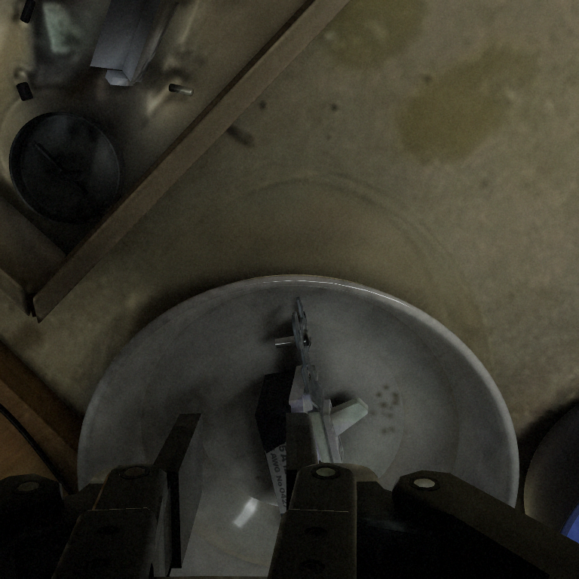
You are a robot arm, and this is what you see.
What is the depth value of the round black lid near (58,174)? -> 232 millimeters
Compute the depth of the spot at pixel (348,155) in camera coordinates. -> 230 millimeters
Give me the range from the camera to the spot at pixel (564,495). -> 221 millimeters
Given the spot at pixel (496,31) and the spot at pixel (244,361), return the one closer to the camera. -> The spot at pixel (496,31)
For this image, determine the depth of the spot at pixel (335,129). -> 228 millimeters
